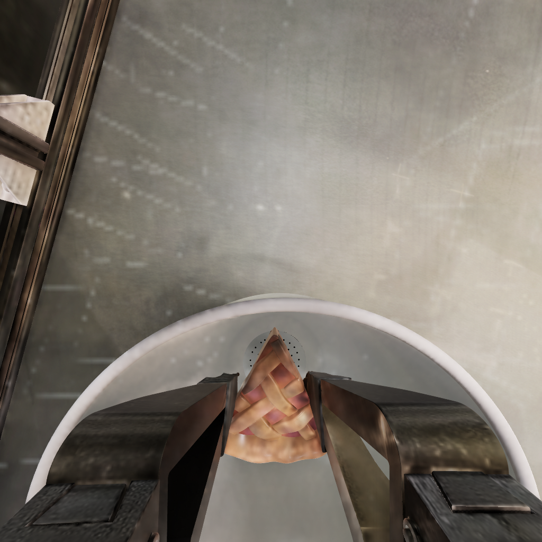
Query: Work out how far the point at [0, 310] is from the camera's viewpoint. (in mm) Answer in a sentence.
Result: Relative to the camera, the point at [0, 310] sits at a depth of 140 millimeters.
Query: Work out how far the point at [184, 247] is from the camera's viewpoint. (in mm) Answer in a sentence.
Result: Relative to the camera, the point at [184, 247] sits at a depth of 158 millimeters.
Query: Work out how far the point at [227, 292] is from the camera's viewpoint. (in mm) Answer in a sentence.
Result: Relative to the camera, the point at [227, 292] sits at a depth of 157 millimeters.
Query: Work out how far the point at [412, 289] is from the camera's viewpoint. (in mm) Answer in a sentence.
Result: Relative to the camera, the point at [412, 289] sits at a depth of 156 millimeters.
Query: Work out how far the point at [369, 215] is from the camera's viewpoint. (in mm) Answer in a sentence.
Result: Relative to the camera, the point at [369, 215] sits at a depth of 157 millimeters.
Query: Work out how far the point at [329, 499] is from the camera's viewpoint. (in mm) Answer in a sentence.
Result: Relative to the camera, the point at [329, 499] sits at a depth of 100 millimeters.
